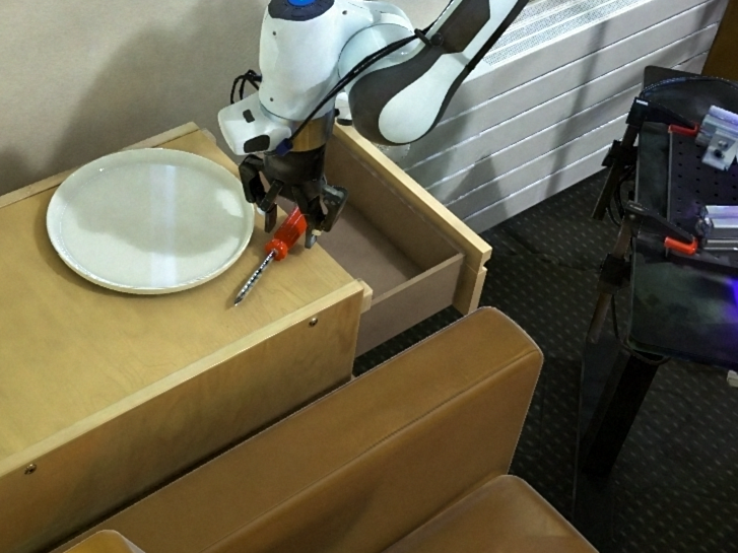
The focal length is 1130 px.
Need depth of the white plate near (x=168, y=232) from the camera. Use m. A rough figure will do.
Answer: 1.4
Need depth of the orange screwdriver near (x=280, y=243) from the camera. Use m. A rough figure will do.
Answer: 1.4
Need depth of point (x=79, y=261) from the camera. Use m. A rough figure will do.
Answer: 1.4
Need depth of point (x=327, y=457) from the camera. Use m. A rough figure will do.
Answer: 1.3
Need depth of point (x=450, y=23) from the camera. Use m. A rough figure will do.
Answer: 1.1
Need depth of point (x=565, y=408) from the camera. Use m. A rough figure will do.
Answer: 2.2
